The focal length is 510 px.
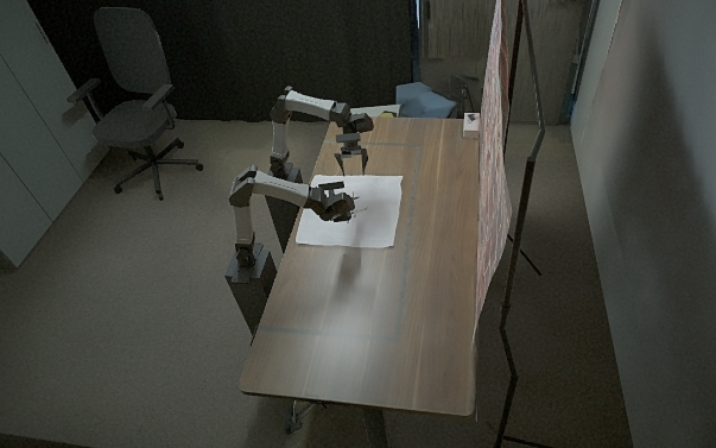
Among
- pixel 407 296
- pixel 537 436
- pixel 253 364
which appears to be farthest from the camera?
pixel 537 436

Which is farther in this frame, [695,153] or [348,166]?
[348,166]

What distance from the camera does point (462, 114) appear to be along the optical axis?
3.49 m

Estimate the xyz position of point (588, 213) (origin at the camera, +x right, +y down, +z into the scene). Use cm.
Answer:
(140.9, -6.5, 312.7)

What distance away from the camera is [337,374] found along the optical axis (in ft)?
5.36

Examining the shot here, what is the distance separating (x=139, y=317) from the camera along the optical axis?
295.5 centimetres

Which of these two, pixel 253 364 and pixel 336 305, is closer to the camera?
pixel 253 364

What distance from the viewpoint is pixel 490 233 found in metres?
1.33

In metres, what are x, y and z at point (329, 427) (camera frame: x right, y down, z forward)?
(-0.133, 0.947, 2.403)

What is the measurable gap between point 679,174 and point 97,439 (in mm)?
2778

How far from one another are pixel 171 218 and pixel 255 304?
1701 mm

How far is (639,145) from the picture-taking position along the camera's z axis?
7.544 ft

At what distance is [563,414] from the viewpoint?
233.0 centimetres

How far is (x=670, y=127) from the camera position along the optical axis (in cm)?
197.2

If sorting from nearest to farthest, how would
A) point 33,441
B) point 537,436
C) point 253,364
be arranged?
point 253,364 → point 537,436 → point 33,441

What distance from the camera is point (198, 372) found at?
8.769 feet

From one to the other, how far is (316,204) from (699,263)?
128.5cm

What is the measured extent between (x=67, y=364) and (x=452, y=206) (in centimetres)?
223.0

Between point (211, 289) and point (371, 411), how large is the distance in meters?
1.69

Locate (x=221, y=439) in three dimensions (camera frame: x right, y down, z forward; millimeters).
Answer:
(-639, 1005, 2418)

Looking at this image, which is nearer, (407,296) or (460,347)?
(460,347)

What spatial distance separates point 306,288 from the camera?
1.88 m

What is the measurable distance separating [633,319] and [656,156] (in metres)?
0.72
